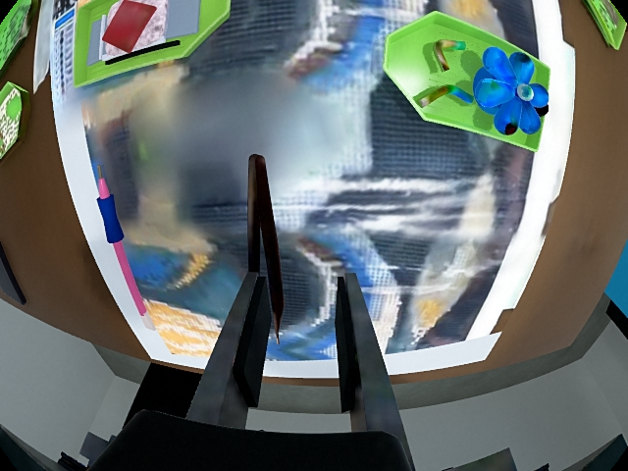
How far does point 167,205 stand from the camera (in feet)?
0.399

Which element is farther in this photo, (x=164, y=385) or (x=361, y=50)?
(x=164, y=385)

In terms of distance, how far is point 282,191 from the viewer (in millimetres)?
119

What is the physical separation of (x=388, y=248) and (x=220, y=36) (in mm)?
131

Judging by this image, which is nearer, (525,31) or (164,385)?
(525,31)

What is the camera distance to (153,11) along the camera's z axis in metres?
0.065

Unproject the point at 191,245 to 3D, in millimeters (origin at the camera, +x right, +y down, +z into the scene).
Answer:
(-67, 6, 133)

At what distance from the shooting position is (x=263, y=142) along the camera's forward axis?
10.8cm

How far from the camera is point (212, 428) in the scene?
15mm

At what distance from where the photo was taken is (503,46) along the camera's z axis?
2.95 inches

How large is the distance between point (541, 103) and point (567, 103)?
53mm

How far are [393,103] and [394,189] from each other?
1.59 inches

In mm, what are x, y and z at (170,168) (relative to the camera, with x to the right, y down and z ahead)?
(-71, -33, 112)

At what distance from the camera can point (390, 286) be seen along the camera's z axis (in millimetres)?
145

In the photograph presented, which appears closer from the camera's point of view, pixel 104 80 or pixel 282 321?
pixel 104 80

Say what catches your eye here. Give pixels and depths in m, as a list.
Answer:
- blue flower ornament [505, 96]: 0.075 m
- red square [128, 31]: 0.068 m
- black tweezers [261, 219]: 0.120 m

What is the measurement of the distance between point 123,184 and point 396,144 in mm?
143

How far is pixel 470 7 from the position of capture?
0.236 ft
